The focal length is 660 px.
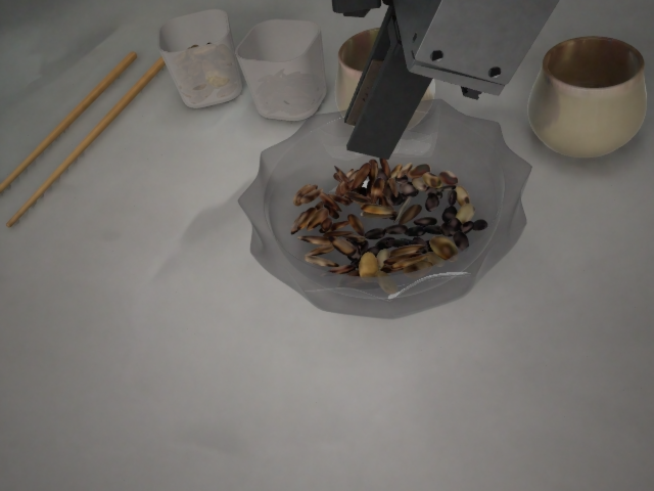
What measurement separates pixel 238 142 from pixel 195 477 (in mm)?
289

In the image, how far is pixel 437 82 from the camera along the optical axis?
567mm

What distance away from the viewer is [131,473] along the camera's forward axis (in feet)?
1.203

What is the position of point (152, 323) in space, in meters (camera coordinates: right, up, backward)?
(-0.116, -0.052, -0.437)

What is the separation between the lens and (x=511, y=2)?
25.1 cm

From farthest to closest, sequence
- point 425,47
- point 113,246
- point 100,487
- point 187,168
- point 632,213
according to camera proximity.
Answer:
point 187,168 > point 113,246 > point 632,213 > point 100,487 > point 425,47

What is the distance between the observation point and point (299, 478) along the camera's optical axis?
0.349m

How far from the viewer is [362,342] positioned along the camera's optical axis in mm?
401

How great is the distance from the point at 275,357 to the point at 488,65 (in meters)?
0.218

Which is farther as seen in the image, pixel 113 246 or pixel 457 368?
pixel 113 246

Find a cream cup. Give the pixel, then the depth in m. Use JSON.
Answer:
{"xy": [595, 105], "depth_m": 0.437}

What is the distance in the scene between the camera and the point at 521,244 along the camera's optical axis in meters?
0.432

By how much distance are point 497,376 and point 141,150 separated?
360 mm

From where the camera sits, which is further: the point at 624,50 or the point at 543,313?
the point at 624,50

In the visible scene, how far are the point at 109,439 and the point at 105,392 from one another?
0.033 meters

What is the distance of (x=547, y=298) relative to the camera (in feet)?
1.314

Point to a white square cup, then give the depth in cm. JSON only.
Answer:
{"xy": [264, 52], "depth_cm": 57.4}

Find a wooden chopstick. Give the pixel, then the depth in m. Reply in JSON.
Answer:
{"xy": [101, 85], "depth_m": 0.639}

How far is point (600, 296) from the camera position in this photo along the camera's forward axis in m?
0.396

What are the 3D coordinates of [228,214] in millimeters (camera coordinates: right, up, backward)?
(-75, 24, -497)
